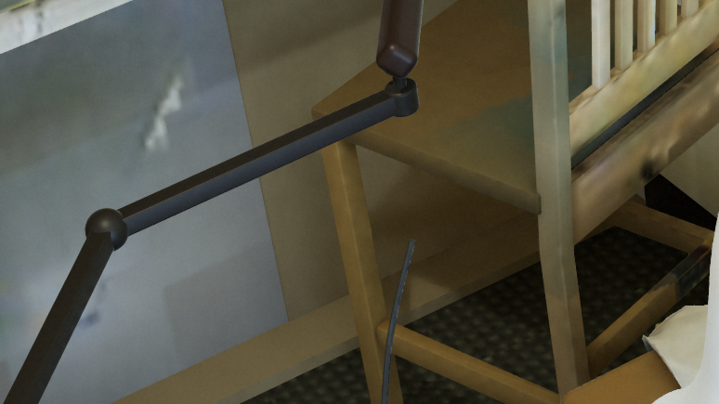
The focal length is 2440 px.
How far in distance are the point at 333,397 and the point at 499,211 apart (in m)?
0.464

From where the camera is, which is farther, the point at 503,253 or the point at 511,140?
the point at 503,253

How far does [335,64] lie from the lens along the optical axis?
3.714 meters

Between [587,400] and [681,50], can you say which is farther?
[681,50]

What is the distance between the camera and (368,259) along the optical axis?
11.348 ft

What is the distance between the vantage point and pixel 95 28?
3.474 meters

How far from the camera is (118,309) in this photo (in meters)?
3.731

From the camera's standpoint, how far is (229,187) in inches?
87.11

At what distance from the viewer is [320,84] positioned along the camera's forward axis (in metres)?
3.717

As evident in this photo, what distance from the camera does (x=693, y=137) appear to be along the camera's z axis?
10.762 ft

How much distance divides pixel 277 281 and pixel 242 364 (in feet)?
0.464

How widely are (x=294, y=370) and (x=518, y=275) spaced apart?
1.346 feet

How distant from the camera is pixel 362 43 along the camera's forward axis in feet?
12.207

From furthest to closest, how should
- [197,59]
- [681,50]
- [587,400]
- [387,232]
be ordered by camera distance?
[387,232] → [197,59] → [681,50] → [587,400]

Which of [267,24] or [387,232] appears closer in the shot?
[267,24]

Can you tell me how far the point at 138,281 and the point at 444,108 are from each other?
688 mm

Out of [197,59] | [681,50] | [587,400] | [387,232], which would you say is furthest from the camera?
[387,232]

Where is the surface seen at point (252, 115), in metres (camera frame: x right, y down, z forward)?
(-0.162, -0.130, 3.681)

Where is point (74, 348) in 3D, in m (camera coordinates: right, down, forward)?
(-0.434, 0.224, 3.725)

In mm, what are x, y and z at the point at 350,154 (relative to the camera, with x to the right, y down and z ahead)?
(-12, -65, 3356)

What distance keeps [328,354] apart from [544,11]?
110.2cm

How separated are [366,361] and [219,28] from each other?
1.750ft

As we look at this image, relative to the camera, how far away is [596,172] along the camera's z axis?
3.124m
